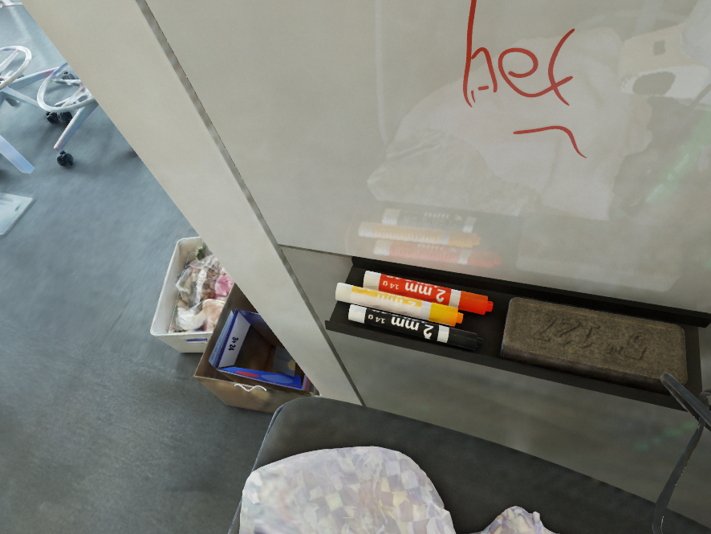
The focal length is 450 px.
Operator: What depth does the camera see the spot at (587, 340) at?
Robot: 35.9 centimetres
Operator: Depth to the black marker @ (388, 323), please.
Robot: 41.1 centimetres
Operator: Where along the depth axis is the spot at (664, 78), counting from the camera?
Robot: 22.7 centimetres
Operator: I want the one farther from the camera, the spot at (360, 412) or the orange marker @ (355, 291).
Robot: The spot at (360, 412)
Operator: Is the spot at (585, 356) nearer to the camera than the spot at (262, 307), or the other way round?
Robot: The spot at (585, 356)
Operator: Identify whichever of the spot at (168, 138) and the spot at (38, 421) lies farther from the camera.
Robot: The spot at (38, 421)
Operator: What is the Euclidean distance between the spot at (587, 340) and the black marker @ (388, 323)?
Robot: 16.1 centimetres
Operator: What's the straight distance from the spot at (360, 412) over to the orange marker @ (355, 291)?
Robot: 18.9 centimetres
